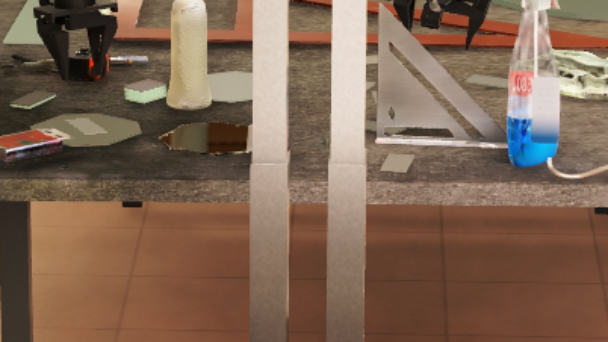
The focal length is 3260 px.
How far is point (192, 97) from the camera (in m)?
4.587
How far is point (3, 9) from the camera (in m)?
5.147
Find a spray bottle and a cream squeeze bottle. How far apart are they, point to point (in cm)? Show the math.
Spray bottle: at (543, 87), depth: about 429.3 cm
Cream squeeze bottle: at (194, 21), depth: about 455.6 cm
Gap in the image plane: about 46.6 cm
Depth gap = 455.6 - 429.3 = 26.3 cm
Straight-line distance = sqrt(gap in the image plane^2 + depth gap^2) = sqrt(46.6^2 + 26.3^2) = 53.5 cm
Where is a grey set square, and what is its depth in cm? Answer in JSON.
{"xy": [421, 102], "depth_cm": 441.8}
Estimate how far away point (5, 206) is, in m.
4.477
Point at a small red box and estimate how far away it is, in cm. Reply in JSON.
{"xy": [46, 139], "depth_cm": 440.4}
